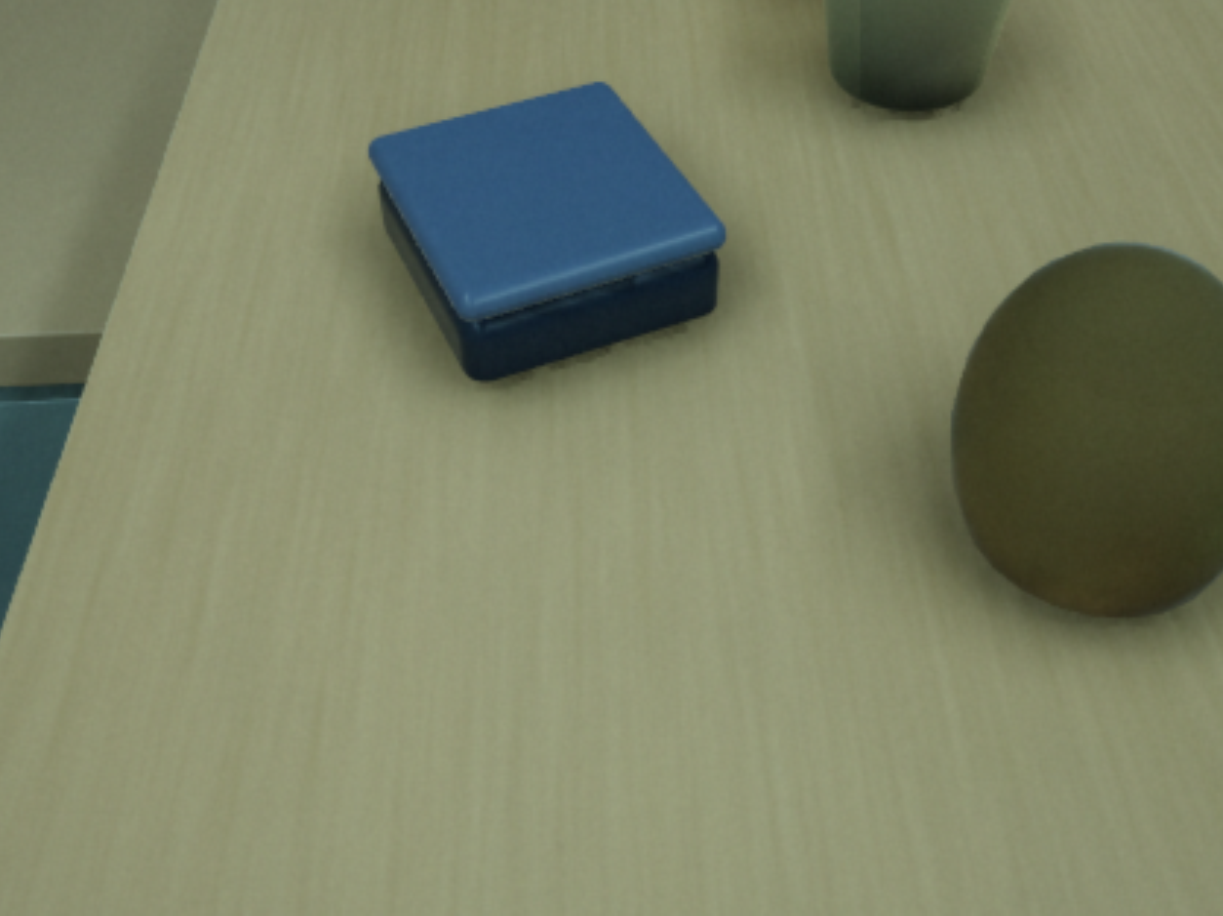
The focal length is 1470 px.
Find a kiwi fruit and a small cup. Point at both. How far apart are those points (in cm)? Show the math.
Kiwi fruit: at (1089, 419), depth ≈ 22.1 cm
Small cup: at (896, 1), depth ≈ 33.1 cm
Offset across the image ≈ 9.3 cm
Depth offset = 33.1 - 22.1 = 11.0 cm
Distance = √(offset across the image² + depth offset²) = √(9.3² + 11.0²) = 14.4 cm
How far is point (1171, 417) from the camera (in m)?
0.218
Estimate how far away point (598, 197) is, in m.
0.294
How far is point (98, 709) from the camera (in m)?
0.237
